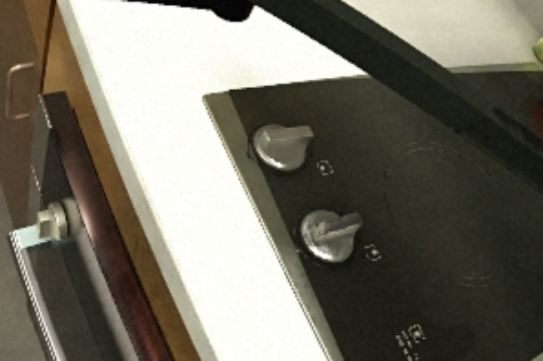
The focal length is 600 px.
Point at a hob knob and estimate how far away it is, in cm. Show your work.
Position in the image: (332, 234)
Endpoints: (300, 234), (353, 237)
Apparent size = sqrt((353 - 300)^2 + (237 - 234)^2) = 53 px
True size ≈ 3.9 cm
Depth = focal length * true size / apparent size = 600 * 3.9 / 53 = 44.2 cm
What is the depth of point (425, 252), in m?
0.467
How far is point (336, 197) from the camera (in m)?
0.452
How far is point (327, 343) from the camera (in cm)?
39.0
